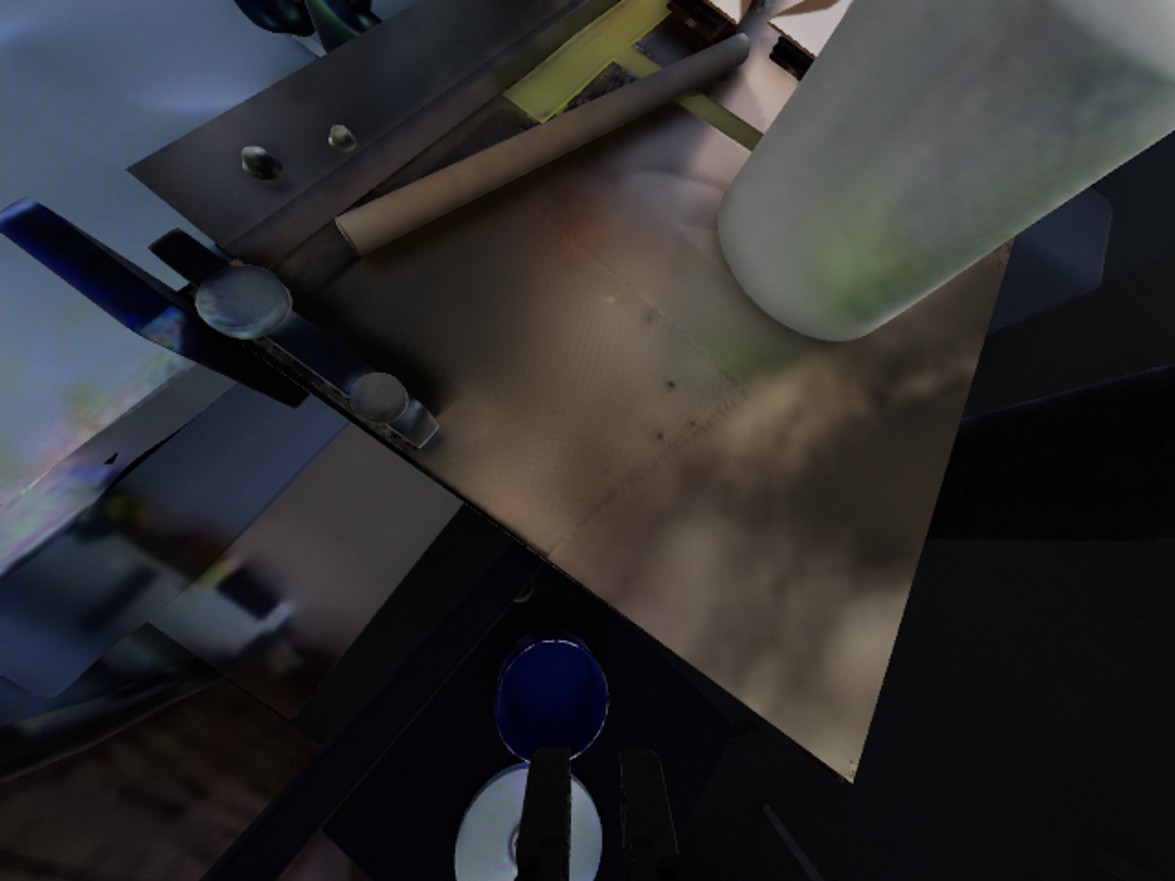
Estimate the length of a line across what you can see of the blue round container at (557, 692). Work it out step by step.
Real size ≈ 12.4 cm
Edge pixels: (495, 694), (607, 694)
Apparent size = 607 - 495 = 112 px
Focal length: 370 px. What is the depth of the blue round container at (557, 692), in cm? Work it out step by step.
Distance = focal length * real size / apparent size = 370 * 12.4 / 112 = 41.0 cm
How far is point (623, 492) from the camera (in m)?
0.135
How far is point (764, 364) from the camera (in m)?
0.163
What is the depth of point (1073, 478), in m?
0.288
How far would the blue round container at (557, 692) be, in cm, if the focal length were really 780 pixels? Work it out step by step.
Distance = focal length * real size / apparent size = 780 * 12.4 / 112 = 86.4 cm
